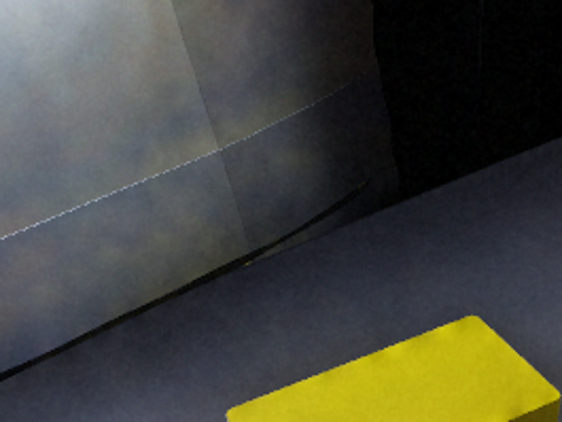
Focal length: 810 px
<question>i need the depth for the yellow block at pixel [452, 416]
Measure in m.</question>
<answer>0.152 metres</answer>
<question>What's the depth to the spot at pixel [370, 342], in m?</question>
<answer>0.195 metres</answer>
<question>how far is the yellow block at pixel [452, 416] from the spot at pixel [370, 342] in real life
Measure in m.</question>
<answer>0.045 metres</answer>
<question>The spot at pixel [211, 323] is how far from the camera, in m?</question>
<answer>0.207 metres</answer>
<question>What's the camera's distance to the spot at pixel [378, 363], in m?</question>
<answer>0.166 metres</answer>
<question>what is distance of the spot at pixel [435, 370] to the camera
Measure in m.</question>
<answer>0.163 metres</answer>
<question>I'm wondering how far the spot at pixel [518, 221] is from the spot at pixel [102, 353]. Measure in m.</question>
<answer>0.122 metres</answer>
